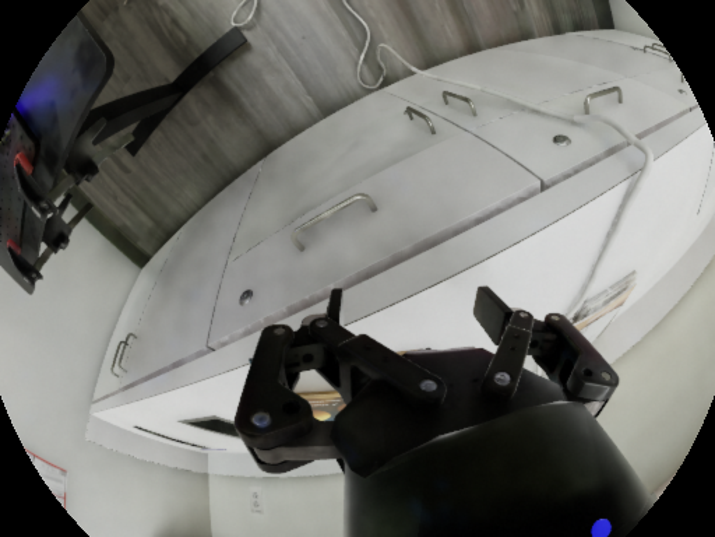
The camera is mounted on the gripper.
> Which has the larger distance to the camera, the cabinet door seen at <330, 174> or the white cable seen at <631, 197>?
The cabinet door is further away.
> Which has the larger distance to the camera, point <278, 81> or point <605, 339>?
Point <278, 81> is further away.
> Which has the larger distance to the camera, point <333, 31> or point <298, 432>?
Point <333, 31> is further away.
> Which has the larger distance to the camera, point <499, 396> or point <437, 256>?
Point <437, 256> is further away.
